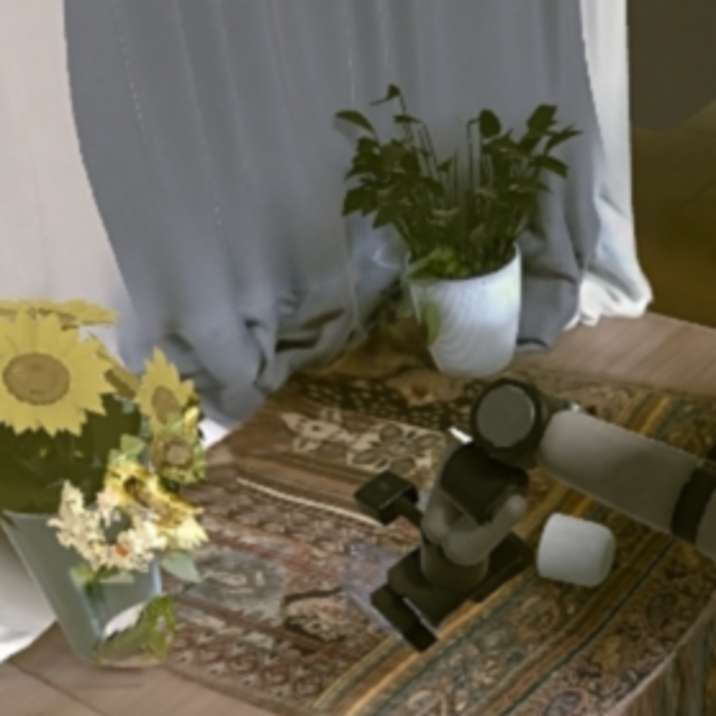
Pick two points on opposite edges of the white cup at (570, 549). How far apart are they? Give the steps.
Real size ~ 8.2 cm
Edge pixels: (539, 542), (613, 560)
Size in pixels = sqrt((613 - 539)**2 + (560 - 542)**2) = 76 px
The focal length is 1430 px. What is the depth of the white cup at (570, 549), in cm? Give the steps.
Distance = focal length * real size / size in pixels = 1430 * 8.2 / 76 = 154.3 cm
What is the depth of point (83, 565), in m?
1.39
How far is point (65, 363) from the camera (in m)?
1.30
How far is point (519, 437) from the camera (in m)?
1.08
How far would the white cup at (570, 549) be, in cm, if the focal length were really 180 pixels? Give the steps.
Distance = focal length * real size / size in pixels = 180 * 8.2 / 76 = 19.4 cm
